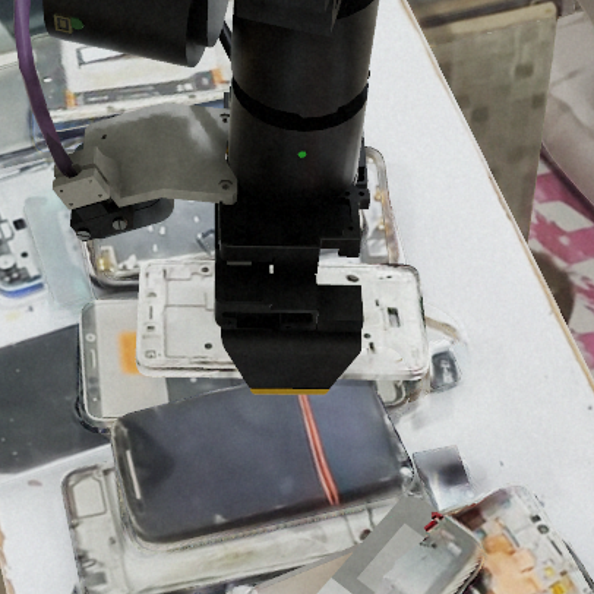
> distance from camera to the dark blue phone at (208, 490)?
The camera sees the dark blue phone at (208, 490) at a depth of 688 mm.
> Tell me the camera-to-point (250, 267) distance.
The depth of point (250, 267) is 633 mm.
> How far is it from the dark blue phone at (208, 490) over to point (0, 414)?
Going straight from the dark blue phone at (208, 490) to point (0, 414) covers 116 mm.
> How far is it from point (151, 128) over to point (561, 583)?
The straight-line distance between point (151, 128) and point (561, 583) is 269 mm.
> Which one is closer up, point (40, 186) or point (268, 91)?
Of point (40, 186) and point (268, 91), the lower depth value goes to point (268, 91).
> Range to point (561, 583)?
Relative to the camera, point (561, 583) sits at a depth of 653 mm.
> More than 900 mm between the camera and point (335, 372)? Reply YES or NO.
NO
